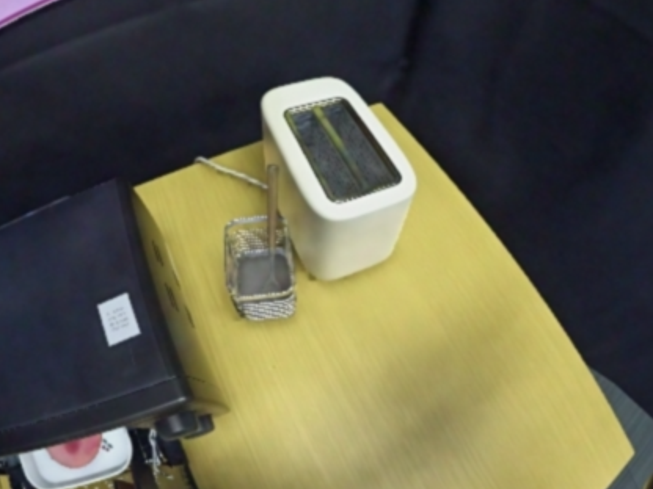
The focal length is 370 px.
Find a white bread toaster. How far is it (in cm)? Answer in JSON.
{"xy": [361, 207], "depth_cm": 36.5}
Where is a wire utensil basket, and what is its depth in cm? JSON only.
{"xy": [251, 278], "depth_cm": 48.6}
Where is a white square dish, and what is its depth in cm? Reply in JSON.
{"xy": [36, 464], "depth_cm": 26.4}
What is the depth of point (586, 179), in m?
0.735
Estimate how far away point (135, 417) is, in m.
0.219
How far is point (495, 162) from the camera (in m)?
0.980
